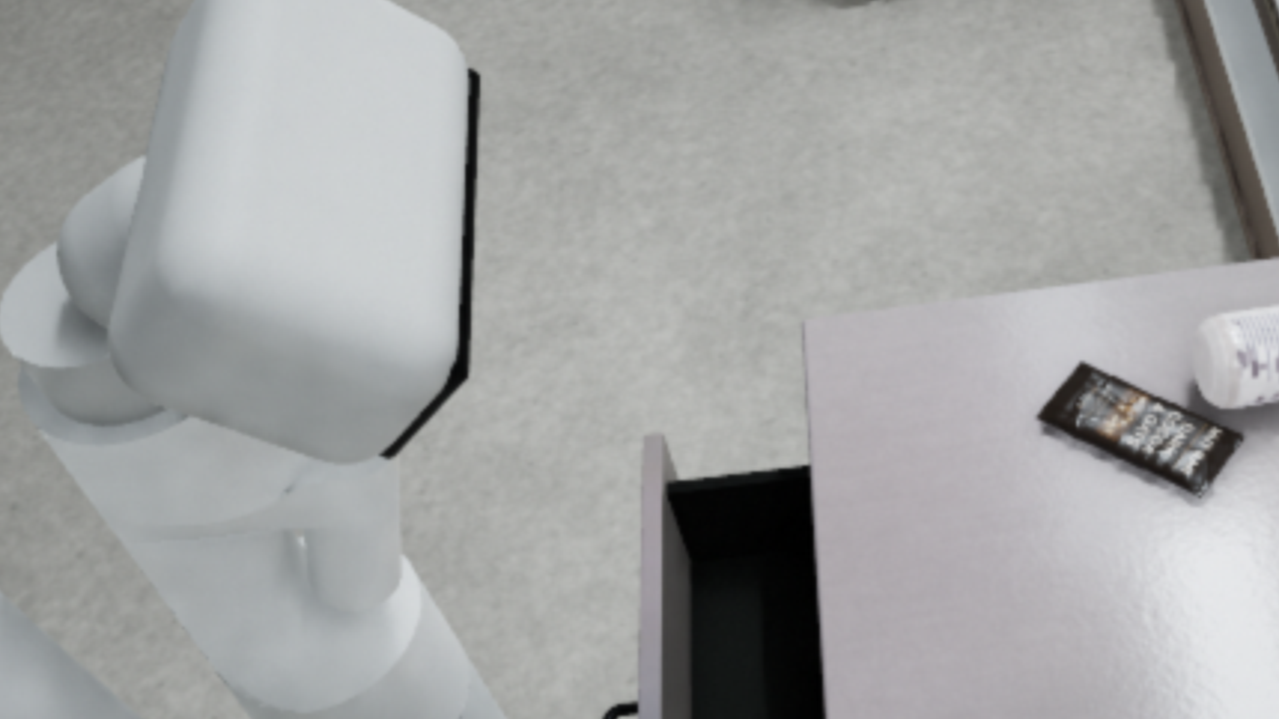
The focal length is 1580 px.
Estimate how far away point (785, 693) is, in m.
1.319
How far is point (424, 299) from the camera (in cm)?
65.8
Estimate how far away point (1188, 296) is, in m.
1.194
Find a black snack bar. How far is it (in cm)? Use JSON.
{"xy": [1191, 463], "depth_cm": 108.7}
